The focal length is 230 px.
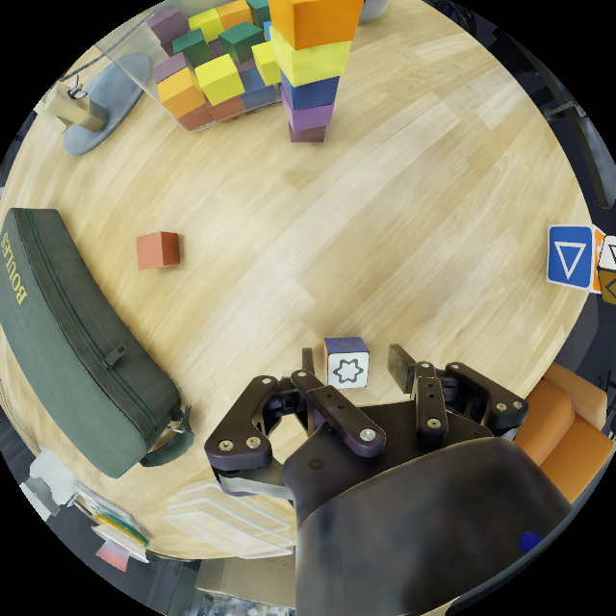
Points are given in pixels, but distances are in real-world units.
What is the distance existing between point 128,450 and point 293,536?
0.334 meters

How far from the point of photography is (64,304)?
0.117 m

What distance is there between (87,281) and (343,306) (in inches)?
9.51

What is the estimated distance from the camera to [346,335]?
0.182 meters

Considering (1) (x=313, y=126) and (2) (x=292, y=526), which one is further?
(2) (x=292, y=526)

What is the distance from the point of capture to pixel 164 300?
0.174 metres

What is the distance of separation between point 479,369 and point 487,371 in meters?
0.015

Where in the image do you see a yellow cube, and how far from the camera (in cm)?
(330, 65), 6.3 cm

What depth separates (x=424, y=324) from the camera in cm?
18.2

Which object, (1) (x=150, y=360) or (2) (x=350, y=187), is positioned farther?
(1) (x=150, y=360)

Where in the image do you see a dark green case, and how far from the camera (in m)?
[74, 312], 0.125 m

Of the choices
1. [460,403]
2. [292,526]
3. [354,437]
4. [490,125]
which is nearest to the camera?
[354,437]

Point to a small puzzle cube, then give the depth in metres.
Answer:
[343, 356], 0.154 metres

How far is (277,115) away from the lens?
0.141 metres

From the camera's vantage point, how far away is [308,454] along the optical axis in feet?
0.223

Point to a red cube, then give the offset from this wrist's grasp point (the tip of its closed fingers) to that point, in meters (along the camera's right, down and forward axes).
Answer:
(148, 249), offset (-0.147, -0.078, -0.032)

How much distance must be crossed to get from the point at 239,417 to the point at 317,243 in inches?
5.00

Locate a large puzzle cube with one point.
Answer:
(563, 242)

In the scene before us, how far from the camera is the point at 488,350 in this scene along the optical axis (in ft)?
0.622

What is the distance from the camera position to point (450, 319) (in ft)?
0.593

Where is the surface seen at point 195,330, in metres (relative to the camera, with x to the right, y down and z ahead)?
(-0.094, 0.019, 0.180)

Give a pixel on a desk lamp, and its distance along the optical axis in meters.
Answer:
[113,129], 0.128 meters

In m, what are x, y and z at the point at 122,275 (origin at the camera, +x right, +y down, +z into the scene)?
(-0.171, -0.030, 0.167)
